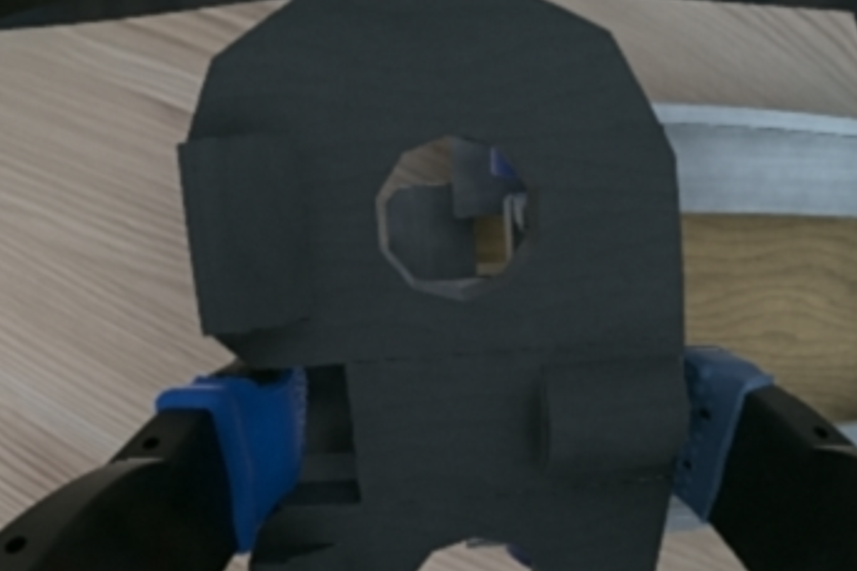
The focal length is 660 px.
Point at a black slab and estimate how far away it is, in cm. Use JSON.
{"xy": [404, 394], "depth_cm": 10.8}
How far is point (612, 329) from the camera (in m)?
0.10
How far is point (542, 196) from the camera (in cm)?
9.7
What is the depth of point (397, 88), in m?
0.09
